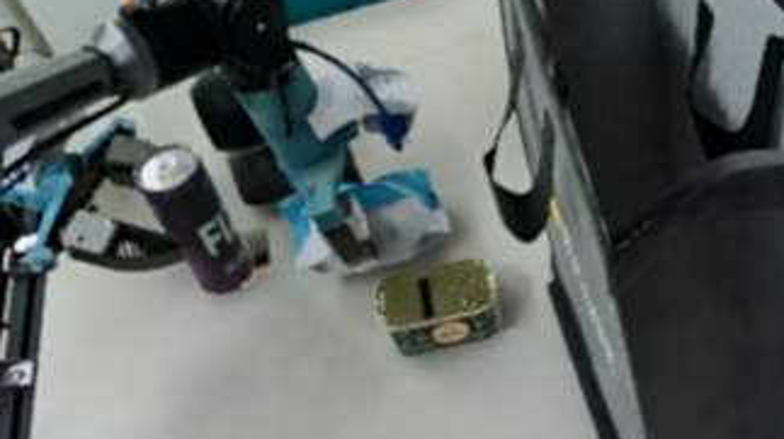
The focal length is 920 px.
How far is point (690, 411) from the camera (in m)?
0.46
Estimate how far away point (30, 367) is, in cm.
84.8
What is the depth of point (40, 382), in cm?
83.4
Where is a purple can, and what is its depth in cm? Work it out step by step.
Location: (195, 212)
Opposite edges: (167, 234), (225, 203)
Apparent size = √((225 − 167)² + (234 − 203)²) = 66 px
Actual size ≈ 5.5 cm
Depth = focal length × actual size / apparent size = 920 × 5.5 / 66 = 76.7 cm
